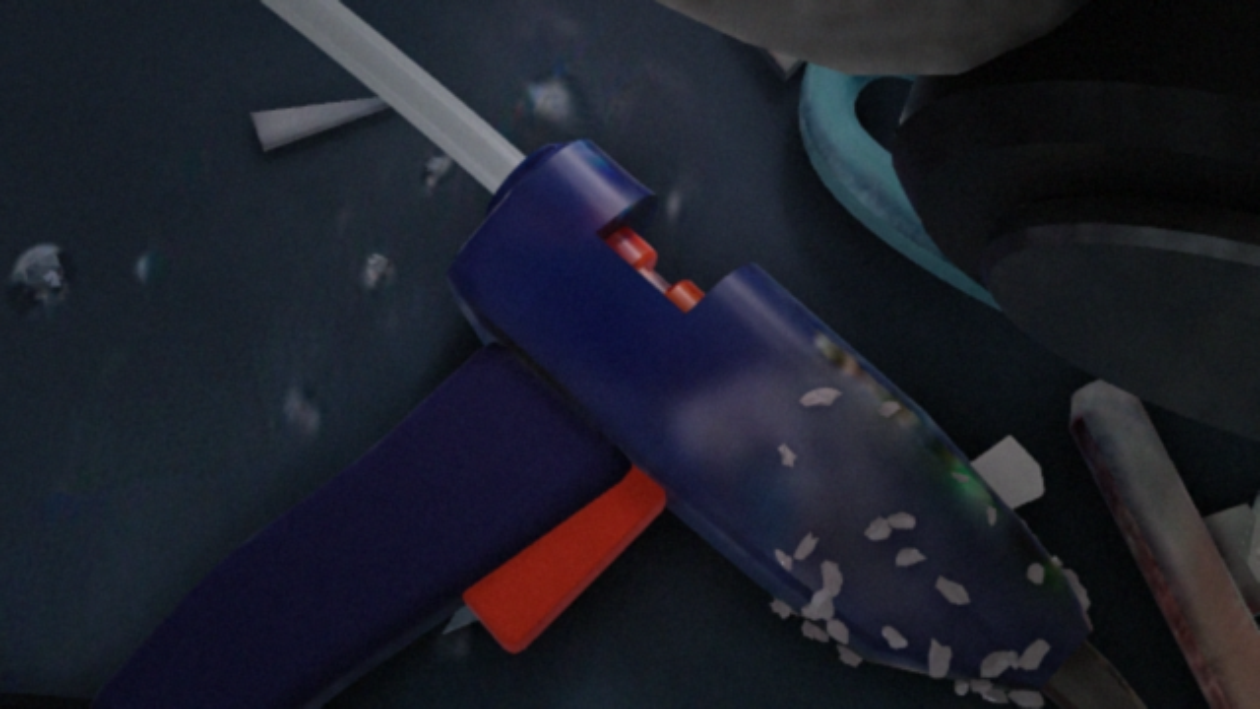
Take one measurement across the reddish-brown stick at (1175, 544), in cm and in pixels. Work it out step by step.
Physical span ≈ 1.1 cm
Edge pixels: (1138, 564), (1206, 529)
Span in the image = √((1206 - 1138)² + (564 - 529)²) = 76 px
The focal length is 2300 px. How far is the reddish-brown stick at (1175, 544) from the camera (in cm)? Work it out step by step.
Depth = focal length × physical span / span in the image = 2300 × 1.1 / 76 = 33.3 cm
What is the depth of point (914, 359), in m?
0.344
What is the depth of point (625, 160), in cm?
35.4
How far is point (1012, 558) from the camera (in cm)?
31.1
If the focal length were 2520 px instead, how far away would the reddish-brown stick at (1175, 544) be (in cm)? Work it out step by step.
Depth = focal length × physical span / span in the image = 2520 × 1.1 / 76 = 36.5 cm
